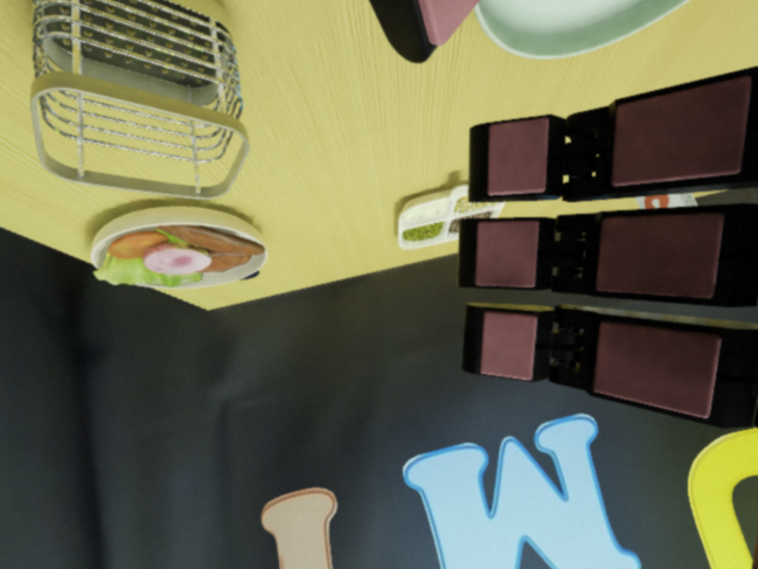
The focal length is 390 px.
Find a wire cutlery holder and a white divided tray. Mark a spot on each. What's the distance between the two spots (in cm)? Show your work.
Wire cutlery holder: at (185, 6), depth ≈ 22.3 cm
White divided tray: at (416, 203), depth ≈ 52.9 cm
Offset in the image plane ≈ 17.5 cm
Depth offset = 52.9 - 22.3 = 30.6 cm
Total distance = √(offset in the image plane² + depth offset²) = √(17.5² + 30.6²) = 35.3 cm
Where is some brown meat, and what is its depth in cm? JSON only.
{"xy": [182, 231], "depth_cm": 45.4}
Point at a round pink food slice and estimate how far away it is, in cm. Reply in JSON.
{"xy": [189, 261], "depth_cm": 52.6}
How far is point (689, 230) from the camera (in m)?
0.109
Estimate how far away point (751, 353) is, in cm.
10.6
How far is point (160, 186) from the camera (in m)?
0.257
